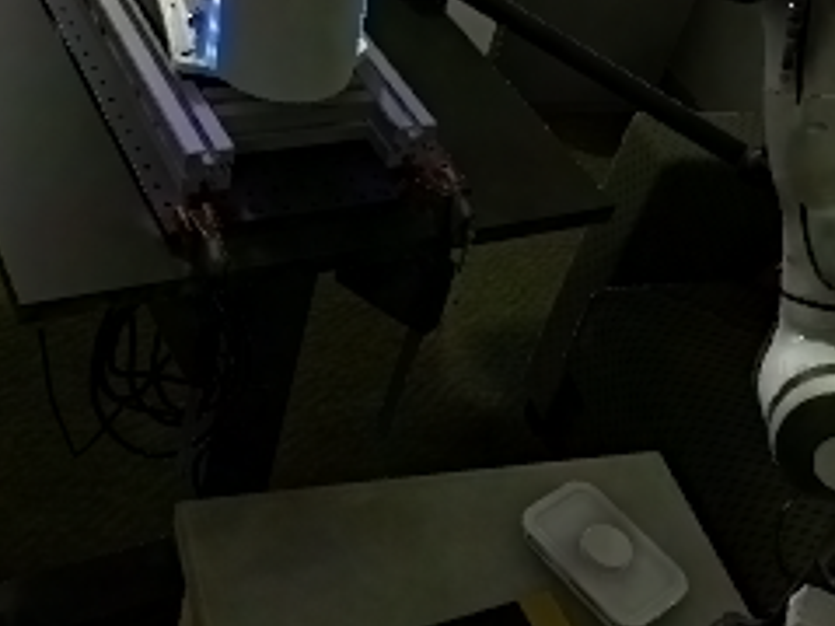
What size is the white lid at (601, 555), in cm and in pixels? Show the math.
Actual size: about 16.0 cm
Edge pixels: (543, 496), (659, 613)
Size in the image = sqrt((659 - 543)^2 + (613 - 496)^2) = 165 px
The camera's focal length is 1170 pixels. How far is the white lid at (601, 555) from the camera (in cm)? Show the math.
Depth = focal length * actual size / size in the image = 1170 * 16.0 / 165 = 113.5 cm
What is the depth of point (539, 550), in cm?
117.8
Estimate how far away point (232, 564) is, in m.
1.112
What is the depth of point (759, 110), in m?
2.460
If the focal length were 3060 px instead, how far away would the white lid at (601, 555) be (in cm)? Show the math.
Depth = focal length * actual size / size in the image = 3060 * 16.0 / 165 = 296.7 cm
